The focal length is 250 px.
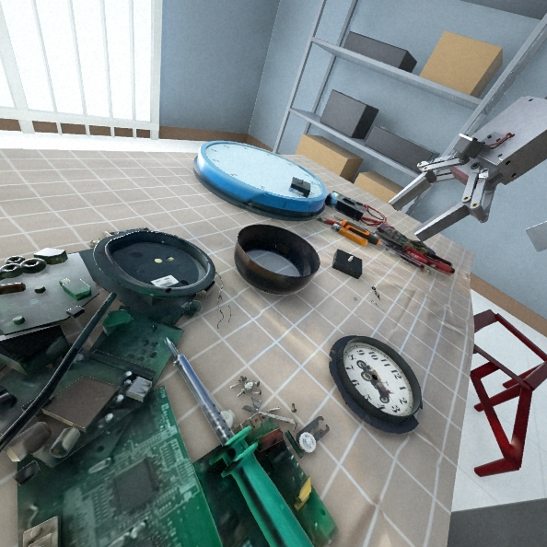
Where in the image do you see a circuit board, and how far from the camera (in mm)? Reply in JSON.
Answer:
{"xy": [52, 287], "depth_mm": 240}

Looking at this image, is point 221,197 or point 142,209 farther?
point 221,197

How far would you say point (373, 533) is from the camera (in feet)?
0.649

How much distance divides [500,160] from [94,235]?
538 millimetres

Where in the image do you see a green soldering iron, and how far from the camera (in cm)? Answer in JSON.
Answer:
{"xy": [250, 474], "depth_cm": 18.4}

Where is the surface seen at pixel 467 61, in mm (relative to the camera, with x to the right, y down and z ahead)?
(1012, -1109, 1369)

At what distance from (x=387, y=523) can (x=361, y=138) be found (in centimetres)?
224.8

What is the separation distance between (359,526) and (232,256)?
345 millimetres

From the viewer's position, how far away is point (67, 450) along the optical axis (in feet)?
0.530

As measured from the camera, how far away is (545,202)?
1594mm

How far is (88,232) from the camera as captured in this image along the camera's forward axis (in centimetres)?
34.7

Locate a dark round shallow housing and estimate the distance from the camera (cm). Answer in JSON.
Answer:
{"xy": [142, 255], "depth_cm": 31.1}

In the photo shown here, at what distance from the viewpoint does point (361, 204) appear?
75.1cm

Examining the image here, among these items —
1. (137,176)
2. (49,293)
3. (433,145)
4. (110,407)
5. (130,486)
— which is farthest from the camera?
(433,145)

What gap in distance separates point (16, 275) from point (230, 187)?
382 millimetres

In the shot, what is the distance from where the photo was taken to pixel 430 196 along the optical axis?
6.401 feet

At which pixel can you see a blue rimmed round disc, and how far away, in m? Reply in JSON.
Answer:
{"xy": [241, 168], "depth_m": 0.604}

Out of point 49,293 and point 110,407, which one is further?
point 49,293

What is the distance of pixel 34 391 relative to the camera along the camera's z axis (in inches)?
7.41

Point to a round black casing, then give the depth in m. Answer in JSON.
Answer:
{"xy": [263, 263], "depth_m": 0.418}

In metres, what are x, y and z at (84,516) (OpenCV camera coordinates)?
(-0.120, 0.154, 0.152)

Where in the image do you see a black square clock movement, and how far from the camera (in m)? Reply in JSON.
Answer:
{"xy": [353, 265], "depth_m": 0.486}

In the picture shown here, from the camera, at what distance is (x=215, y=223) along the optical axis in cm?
47.2
